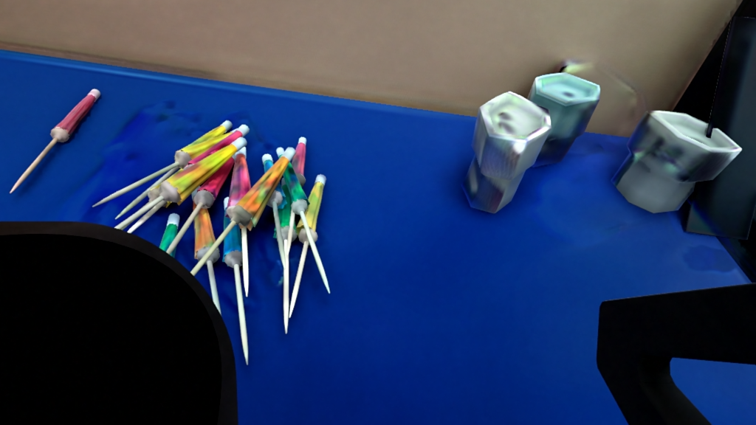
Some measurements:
Q1. The pink paper umbrella pick near <57, 135>: lateral and vertical shift needed to align the TCP?
A1. Left 0.167 meters and up 0.048 meters.

Q2. The yellow pick near <169, 190>: lateral and vertical shift needed to align the TCP?
A2. Left 0.088 meters and up 0.022 meters.

Q3. The silvery hexagonal block near <501, 170>: lateral and vertical shift needed to align the TCP?
A3. Right 0.069 meters and up 0.029 meters.

Q4. Point <31, 125>: lateral and vertical shift needed to align the TCP?
A4. Left 0.190 meters and up 0.054 meters.

Q5. The orange pick near <244, 217>: lateral and vertical shift needed to align the TCP?
A5. Left 0.053 meters and up 0.011 meters.

Q6. Point <325, 362>: lateral and vertical shift needed to align the TCP?
A6. Left 0.017 meters and down 0.044 meters.

